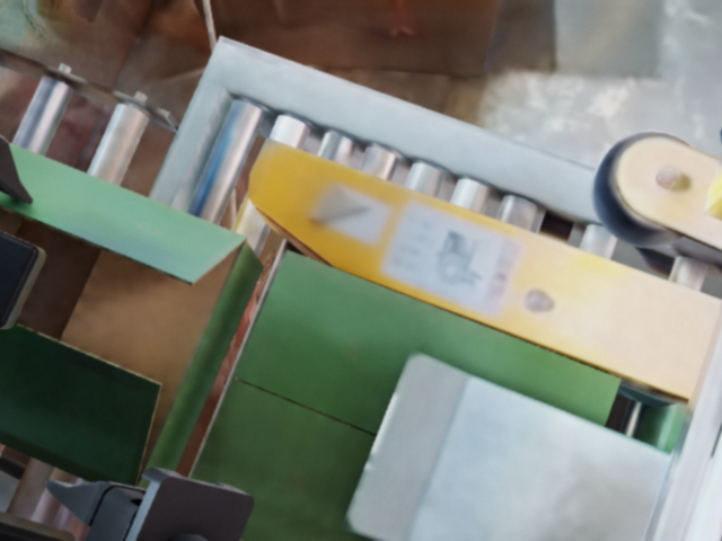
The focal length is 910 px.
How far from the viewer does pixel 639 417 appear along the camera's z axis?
2.205 feet

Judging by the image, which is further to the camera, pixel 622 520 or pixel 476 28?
pixel 476 28

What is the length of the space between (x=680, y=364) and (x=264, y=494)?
282 millimetres

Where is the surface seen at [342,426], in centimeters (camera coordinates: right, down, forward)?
(-1.2, 10.1, 59.1)

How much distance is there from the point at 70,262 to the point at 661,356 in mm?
409

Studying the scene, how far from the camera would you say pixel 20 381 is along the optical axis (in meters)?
0.578

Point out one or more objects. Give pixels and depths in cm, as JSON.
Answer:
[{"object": "metal conveyor roller", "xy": [248, 120], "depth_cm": 73.3}]

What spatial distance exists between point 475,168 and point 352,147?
100 millimetres

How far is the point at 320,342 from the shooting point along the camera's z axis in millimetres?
601

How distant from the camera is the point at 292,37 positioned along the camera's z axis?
140.8 centimetres

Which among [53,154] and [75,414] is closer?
[75,414]

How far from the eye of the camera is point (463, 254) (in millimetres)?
610

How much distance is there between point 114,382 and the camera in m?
0.560

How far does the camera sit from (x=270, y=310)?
23.91 inches

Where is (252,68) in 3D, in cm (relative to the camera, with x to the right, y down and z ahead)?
(-8.8, -16.4, 73.9)

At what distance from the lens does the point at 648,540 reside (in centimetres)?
51.3

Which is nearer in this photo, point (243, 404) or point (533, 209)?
point (243, 404)

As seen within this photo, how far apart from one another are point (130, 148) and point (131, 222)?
0.569 ft
